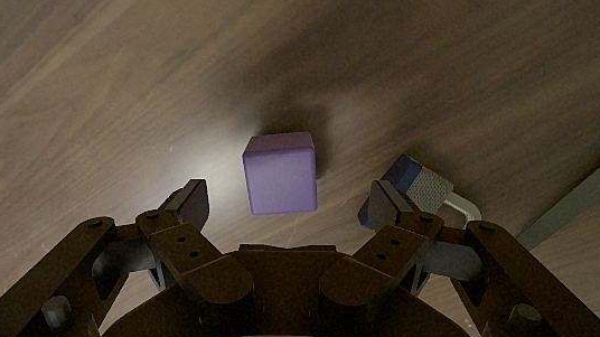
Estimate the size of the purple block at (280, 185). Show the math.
Actual size ~ 5.2 cm
Endpoints: (277, 134), (282, 213)
Size in the image = sqrt((282 - 277)**2 + (213 - 134)**2) = 79 px
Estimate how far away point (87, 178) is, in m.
0.21
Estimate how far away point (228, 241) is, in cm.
23.6
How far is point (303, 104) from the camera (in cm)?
18.8
